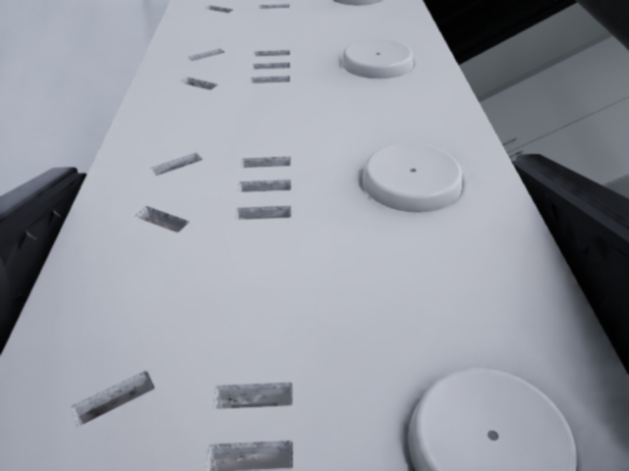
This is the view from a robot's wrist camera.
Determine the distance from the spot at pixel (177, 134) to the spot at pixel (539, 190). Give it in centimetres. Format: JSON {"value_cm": 5.9}
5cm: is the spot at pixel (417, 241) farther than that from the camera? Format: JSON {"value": true}
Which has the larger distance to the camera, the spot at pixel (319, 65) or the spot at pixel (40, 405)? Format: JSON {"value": "spot at pixel (319, 65)"}
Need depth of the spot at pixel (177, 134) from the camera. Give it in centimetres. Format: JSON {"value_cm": 9.3}
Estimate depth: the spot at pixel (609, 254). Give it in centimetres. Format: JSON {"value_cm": 6.1}
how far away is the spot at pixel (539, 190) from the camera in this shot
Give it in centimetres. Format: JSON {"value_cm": 7.9}
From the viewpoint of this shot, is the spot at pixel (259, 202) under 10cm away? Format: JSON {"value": true}
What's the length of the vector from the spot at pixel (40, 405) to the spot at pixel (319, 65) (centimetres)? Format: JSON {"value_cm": 8.3}
